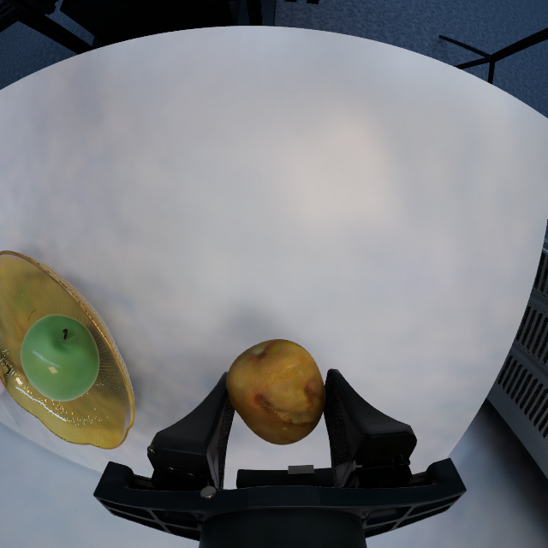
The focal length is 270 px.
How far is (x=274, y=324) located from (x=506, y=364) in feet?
1.92

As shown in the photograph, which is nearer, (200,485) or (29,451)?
(200,485)

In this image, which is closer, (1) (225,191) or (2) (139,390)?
(1) (225,191)

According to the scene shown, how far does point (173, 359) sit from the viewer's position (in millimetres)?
232

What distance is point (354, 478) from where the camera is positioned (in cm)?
8.3

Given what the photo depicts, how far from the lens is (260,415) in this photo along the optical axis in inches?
4.61

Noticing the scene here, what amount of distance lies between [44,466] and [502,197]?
76.7cm

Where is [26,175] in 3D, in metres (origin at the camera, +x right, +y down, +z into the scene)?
(-0.247, -0.098, 0.179)

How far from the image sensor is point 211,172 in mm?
185

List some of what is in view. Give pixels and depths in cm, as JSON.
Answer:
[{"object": "green apple", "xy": [49, 347], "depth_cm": 15.8}, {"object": "brown oval produce", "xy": [273, 408], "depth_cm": 11.7}]

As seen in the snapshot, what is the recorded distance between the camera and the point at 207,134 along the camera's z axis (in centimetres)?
17.6

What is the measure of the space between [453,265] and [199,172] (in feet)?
0.72

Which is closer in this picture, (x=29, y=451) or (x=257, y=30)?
(x=257, y=30)

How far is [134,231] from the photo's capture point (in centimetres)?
19.8

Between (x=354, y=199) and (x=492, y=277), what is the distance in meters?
0.16

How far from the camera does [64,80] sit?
0.15 metres

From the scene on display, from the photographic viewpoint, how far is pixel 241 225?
196 mm

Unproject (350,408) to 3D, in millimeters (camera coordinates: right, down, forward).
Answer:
(33, 58, 105)
